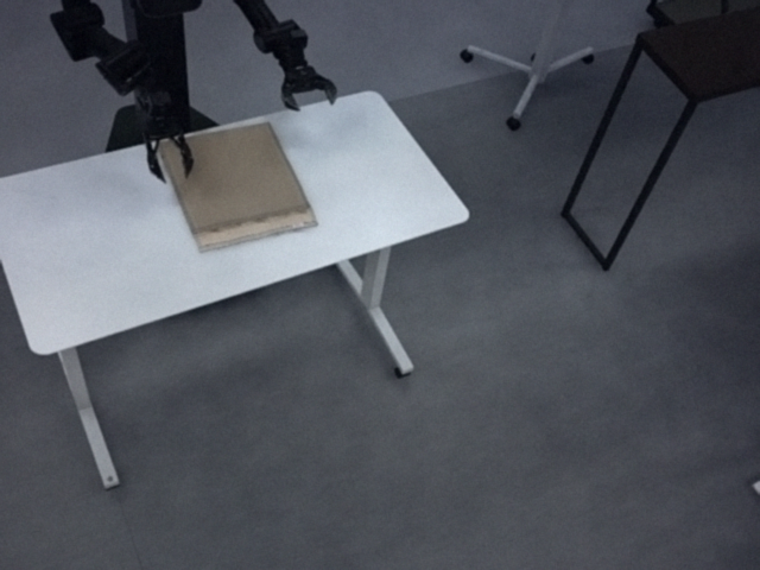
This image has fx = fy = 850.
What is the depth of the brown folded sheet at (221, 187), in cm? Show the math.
Actual size ~ 33.5 cm
Opposite edges: (177, 197), (294, 171)
Apparent size = sqrt((294 - 177)**2 + (197 - 171)**2) = 120 px
Distance = focal length * actual size / apparent size = 850 * 33.5 / 120 = 237.3 cm
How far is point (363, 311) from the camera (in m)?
3.126
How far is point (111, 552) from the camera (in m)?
2.462
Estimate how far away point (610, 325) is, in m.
3.240
